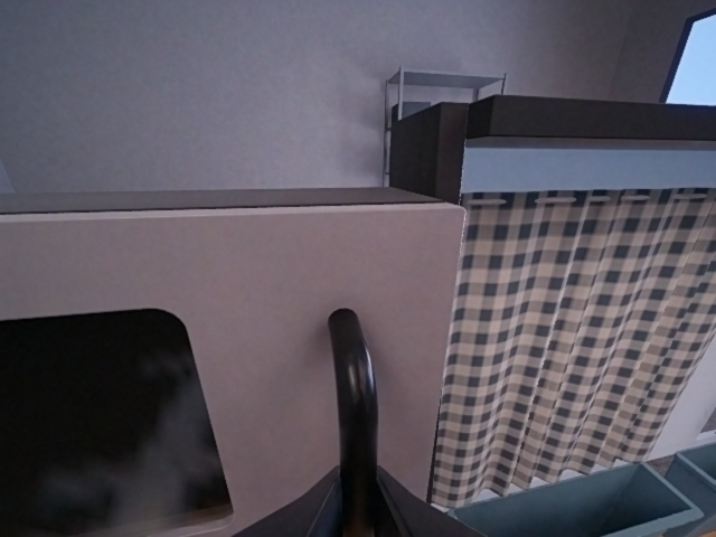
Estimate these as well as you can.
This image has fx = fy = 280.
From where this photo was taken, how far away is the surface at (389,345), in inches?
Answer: 3.7 inches
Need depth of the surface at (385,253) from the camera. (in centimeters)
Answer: 8.2 centimeters
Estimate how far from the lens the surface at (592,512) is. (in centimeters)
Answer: 34.4 centimeters
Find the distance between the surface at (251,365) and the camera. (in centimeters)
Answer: 8.7 centimeters
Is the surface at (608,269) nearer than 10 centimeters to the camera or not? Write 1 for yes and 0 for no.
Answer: 0
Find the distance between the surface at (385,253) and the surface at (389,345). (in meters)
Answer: 0.033 meters
